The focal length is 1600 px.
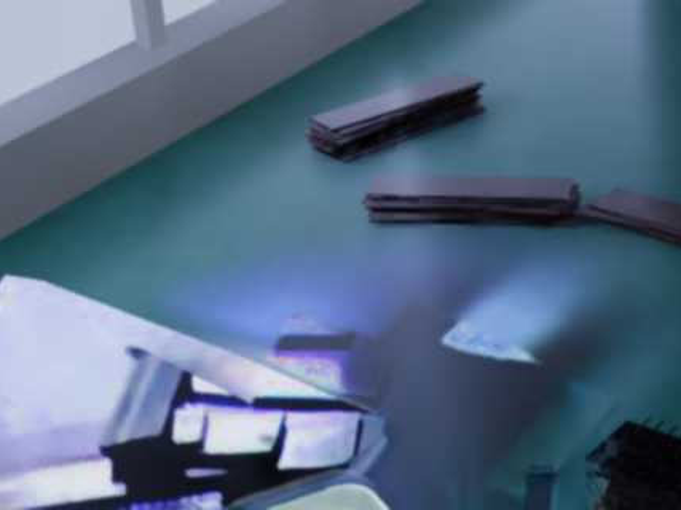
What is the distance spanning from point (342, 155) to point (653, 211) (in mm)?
496

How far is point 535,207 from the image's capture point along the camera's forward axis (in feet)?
6.73

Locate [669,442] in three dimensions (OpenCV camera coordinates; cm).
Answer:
(29.8, 17.0, 145.2)

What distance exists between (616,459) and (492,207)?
67.7 centimetres

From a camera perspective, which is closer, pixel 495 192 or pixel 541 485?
pixel 541 485

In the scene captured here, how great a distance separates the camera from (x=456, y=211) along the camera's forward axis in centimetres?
208.4

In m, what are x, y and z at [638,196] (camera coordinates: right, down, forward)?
(0.384, -0.075, 2.058)

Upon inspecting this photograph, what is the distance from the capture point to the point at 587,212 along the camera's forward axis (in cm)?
204.3

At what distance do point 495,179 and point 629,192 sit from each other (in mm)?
175

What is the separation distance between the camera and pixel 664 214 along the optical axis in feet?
6.58

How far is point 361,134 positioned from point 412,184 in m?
0.21

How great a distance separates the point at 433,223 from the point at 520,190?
0.12 metres

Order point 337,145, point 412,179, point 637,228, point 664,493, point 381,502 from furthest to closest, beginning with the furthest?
point 337,145, point 412,179, point 637,228, point 381,502, point 664,493

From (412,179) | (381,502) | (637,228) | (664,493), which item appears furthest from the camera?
(412,179)

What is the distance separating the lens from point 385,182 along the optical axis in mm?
2134

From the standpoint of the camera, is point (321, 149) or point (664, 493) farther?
point (321, 149)

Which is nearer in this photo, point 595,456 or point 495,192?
point 595,456

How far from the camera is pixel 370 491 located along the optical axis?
1523mm

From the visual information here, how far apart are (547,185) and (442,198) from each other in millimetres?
138

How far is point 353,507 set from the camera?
1532 millimetres

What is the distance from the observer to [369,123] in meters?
2.31

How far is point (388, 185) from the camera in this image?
83.62 inches

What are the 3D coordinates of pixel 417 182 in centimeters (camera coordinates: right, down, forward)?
(10.2, -9.6, 212.5)
